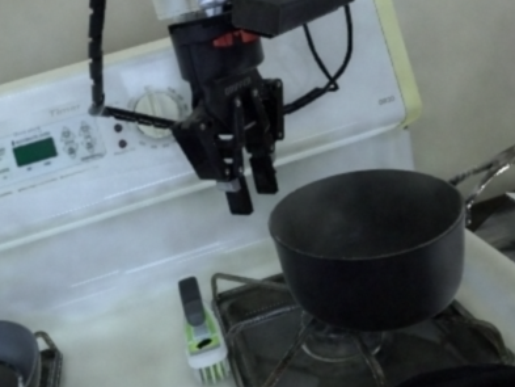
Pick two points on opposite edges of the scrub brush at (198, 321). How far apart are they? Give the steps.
True size ≈ 10.6 cm
Edge pixels: (187, 274), (214, 382)
Apparent size = √((214 − 187)² + (382 − 274)²) = 111 px
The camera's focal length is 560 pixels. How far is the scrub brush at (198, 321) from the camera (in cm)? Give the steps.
Depth = focal length × true size / apparent size = 560 × 10.6 / 111 = 53.5 cm
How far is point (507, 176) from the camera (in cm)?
100.6
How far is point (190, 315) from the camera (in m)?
0.506
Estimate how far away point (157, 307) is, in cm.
65.4
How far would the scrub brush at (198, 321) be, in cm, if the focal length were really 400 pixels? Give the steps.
Depth = focal length × true size / apparent size = 400 × 10.6 / 111 = 38.2 cm
